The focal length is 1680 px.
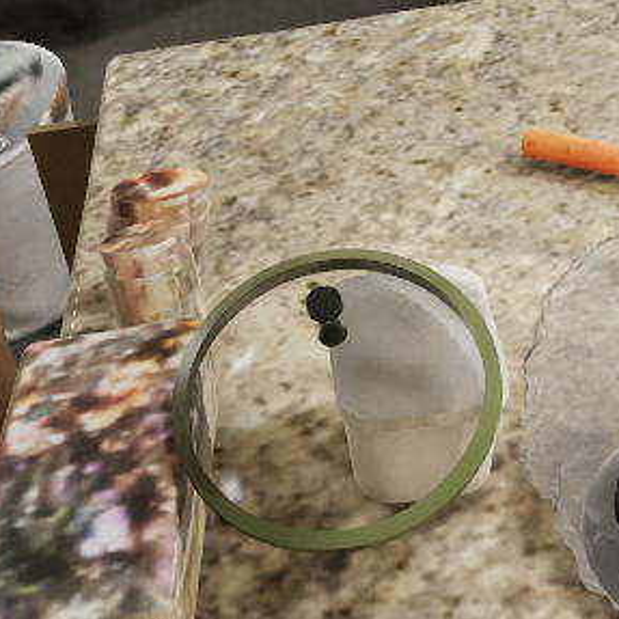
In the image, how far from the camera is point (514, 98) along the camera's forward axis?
41.32 inches

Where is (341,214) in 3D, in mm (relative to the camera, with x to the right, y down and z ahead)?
(19, -55, 981)

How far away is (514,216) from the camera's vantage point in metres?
0.951

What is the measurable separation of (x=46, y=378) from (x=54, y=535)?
11.1cm

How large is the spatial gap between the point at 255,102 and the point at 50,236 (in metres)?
1.467

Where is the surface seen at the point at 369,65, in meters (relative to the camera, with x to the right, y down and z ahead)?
(0.040, -0.161, 1.112)

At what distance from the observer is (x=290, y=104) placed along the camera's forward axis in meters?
1.091

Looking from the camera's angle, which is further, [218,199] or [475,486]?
[218,199]

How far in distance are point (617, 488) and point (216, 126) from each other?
17.70 inches

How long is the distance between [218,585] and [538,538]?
14.5 centimetres

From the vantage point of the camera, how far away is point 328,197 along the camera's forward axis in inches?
39.29

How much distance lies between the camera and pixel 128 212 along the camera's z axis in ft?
3.009

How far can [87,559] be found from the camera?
0.711 m

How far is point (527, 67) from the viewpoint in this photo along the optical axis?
1075 mm

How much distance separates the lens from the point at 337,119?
1.066m

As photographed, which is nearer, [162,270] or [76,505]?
[76,505]
